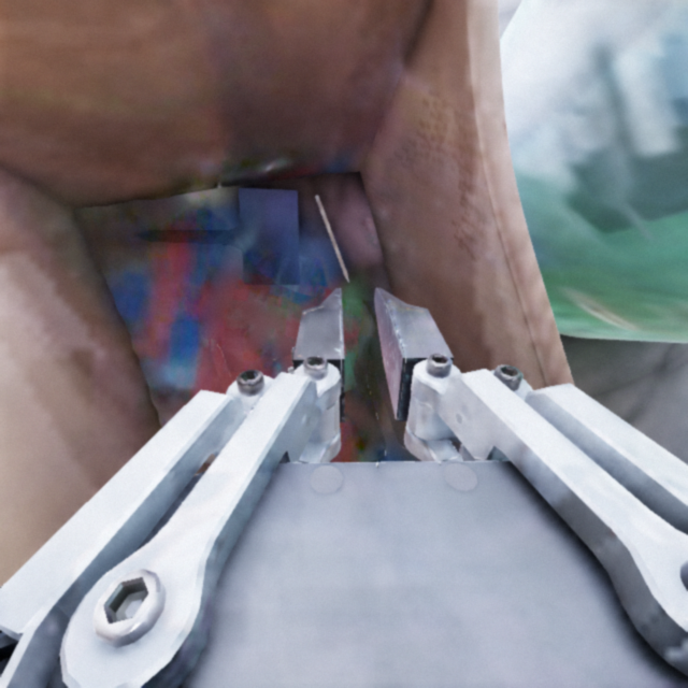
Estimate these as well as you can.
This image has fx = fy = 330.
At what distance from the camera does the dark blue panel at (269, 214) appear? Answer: It's roughly 21.9cm from the lens.
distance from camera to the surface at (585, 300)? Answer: Approximately 18.9cm.
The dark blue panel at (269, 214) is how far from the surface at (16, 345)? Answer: About 14.8cm apart.
